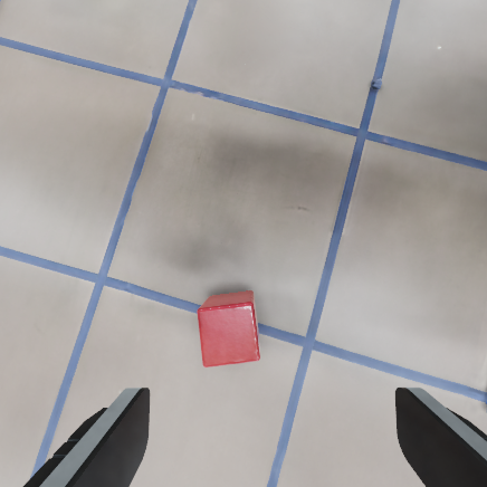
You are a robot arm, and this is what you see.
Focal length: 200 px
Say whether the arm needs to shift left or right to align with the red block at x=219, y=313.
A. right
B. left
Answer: B
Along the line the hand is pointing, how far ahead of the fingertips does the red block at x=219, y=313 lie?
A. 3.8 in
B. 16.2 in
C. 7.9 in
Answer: A
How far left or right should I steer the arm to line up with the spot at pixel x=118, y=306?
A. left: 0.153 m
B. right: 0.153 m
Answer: A
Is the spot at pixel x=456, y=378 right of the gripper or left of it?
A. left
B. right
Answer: B
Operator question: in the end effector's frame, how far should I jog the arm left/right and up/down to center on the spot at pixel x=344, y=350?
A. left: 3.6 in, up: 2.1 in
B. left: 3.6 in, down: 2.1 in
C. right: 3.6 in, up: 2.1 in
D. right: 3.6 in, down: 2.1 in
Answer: D
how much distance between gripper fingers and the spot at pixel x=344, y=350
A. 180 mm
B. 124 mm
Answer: A
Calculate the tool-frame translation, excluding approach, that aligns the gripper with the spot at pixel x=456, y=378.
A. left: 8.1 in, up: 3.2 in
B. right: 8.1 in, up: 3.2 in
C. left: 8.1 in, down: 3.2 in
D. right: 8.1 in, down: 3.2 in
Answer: D
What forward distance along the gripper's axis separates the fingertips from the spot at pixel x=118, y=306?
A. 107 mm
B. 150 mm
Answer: B
